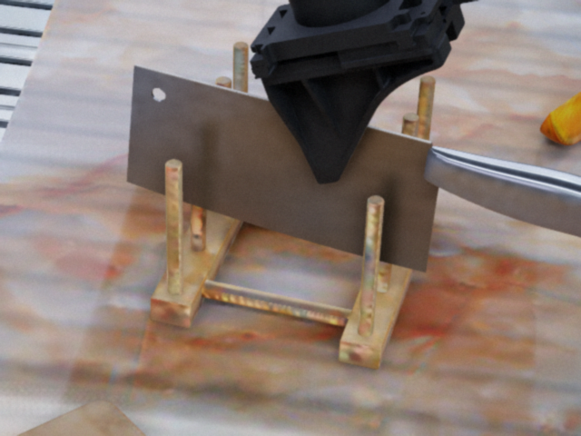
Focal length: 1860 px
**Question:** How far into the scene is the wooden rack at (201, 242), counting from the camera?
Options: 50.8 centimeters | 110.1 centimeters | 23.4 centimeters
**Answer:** 110.1 centimeters

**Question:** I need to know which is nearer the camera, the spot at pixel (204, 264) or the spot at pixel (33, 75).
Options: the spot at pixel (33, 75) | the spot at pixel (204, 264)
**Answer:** the spot at pixel (204, 264)

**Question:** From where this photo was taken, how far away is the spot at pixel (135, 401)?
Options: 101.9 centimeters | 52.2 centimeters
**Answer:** 101.9 centimeters

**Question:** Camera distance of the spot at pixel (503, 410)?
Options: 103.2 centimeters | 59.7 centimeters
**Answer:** 103.2 centimeters

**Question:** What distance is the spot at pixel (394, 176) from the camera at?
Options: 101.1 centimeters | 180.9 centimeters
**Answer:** 101.1 centimeters

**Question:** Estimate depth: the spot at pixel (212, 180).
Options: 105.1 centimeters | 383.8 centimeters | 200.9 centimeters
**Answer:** 105.1 centimeters

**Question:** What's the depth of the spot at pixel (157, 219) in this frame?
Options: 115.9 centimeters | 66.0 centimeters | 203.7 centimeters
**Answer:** 115.9 centimeters

